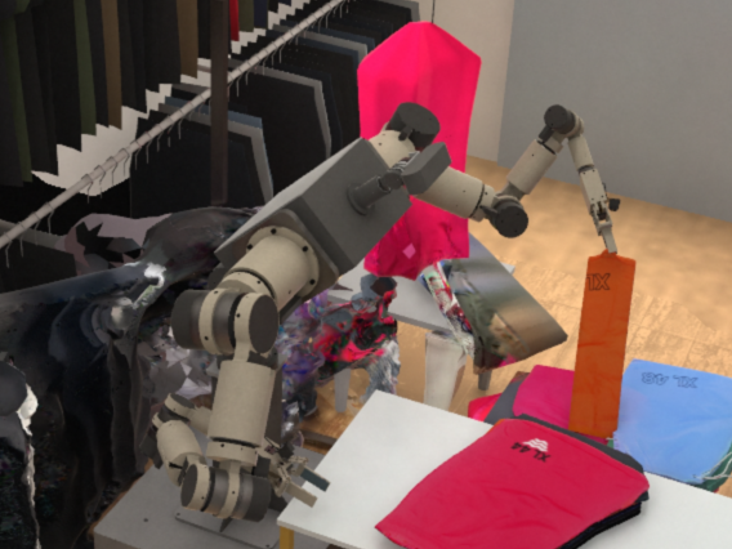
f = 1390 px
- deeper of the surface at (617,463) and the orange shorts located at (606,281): The orange shorts located at (606,281)
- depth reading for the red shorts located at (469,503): 2.60 meters
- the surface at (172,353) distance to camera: 3.50 meters
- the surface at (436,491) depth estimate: 2.62 meters
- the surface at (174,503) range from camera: 3.30 meters
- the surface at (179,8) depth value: 3.40 meters
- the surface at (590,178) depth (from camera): 3.23 meters
